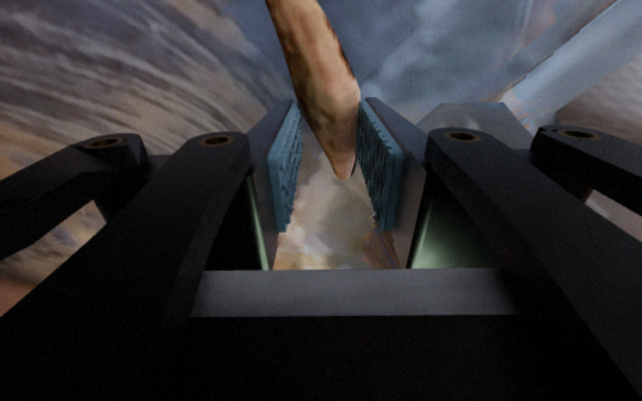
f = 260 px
[request] How far are the point at x=586, y=2 and the sweet potato at x=326, y=57 from each other?
A: 3.0 centimetres B: 12.2 centimetres C: 6.1 centimetres
[reply] B: 12.2 centimetres
[request] the sweet potato at x=326, y=57 or the point at x=22, y=257 nearer to camera
A: the sweet potato at x=326, y=57 B: the point at x=22, y=257
[reply] A: the sweet potato at x=326, y=57
[request] Can you tell me which is farther away, the point at x=302, y=263 or the point at x=429, y=72?
A: the point at x=429, y=72 B: the point at x=302, y=263
[reply] B: the point at x=302, y=263
[request] Depth to the point at x=87, y=146, please.
A: 4.4 centimetres B: 16.3 centimetres C: 10.5 centimetres D: 6.8 centimetres
[reply] A: 4.4 centimetres
